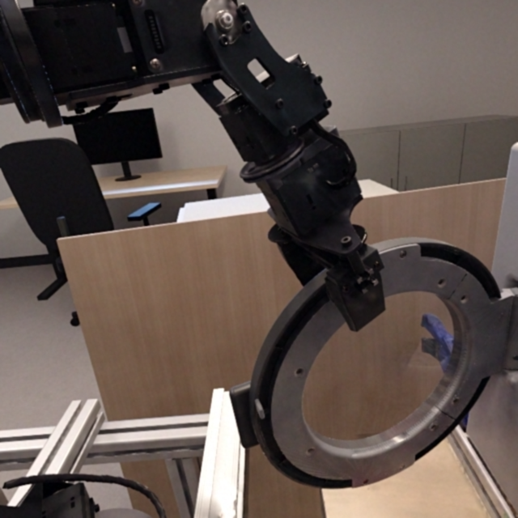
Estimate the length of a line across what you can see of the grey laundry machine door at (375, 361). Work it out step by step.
Real size ≈ 22.8 cm
Endpoints: (284, 476), (463, 250)
Apparent size = √((463 - 284)² + (476 - 250)²) = 288 px
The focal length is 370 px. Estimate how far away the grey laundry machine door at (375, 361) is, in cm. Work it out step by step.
Distance = focal length · real size / apparent size = 370 · 22.8 / 288 = 29.3 cm
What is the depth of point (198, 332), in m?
0.813
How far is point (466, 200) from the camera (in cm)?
80.5
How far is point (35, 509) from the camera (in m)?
0.202
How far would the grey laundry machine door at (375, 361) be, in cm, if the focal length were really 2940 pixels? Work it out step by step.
Distance = focal length · real size / apparent size = 2940 · 22.8 / 288 = 232.8 cm
